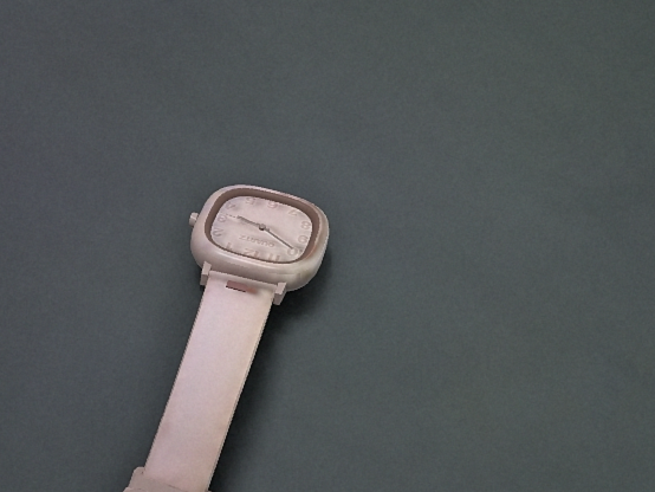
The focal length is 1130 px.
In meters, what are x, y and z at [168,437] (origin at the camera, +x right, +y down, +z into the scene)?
(-0.035, 0.042, 0.249)

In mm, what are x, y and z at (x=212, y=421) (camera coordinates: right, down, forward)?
(-25, 39, 249)

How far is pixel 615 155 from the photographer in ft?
1.136

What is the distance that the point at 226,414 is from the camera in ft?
0.821

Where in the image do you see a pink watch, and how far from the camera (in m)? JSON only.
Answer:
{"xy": [287, 232], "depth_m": 0.291}

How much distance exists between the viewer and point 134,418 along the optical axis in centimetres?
27.2

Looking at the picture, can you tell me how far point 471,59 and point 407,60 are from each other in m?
0.021

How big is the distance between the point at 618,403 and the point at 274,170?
0.115 metres

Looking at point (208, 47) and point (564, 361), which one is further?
point (208, 47)

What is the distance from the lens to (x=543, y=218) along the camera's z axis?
1.072 ft

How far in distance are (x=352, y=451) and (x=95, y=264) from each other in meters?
0.084

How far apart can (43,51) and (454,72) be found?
0.128m

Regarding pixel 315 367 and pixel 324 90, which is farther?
pixel 324 90

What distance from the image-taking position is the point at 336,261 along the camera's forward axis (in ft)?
1.011

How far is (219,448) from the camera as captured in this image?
0.248 meters

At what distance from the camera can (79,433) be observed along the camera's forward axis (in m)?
0.267

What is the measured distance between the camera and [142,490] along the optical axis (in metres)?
0.247

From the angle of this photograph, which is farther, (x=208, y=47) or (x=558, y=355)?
(x=208, y=47)
